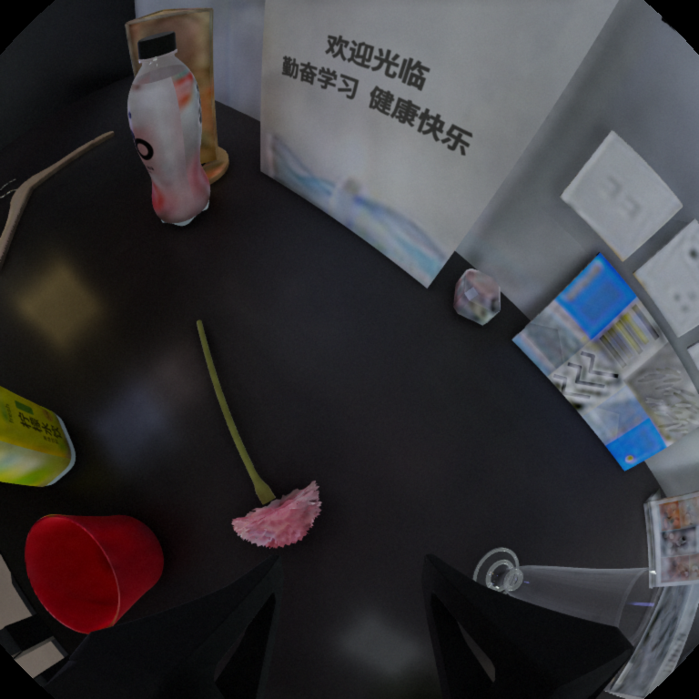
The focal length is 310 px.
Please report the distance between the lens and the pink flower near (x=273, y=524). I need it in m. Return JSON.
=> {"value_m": 0.161}
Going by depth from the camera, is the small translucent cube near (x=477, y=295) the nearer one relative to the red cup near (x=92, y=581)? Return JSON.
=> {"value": false}
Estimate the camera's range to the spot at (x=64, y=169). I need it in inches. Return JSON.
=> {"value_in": 12.0}
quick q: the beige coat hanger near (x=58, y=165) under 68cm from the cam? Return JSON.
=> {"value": true}
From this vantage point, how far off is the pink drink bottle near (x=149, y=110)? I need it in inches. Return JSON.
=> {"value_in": 6.4}
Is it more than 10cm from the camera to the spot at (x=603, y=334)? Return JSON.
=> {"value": true}
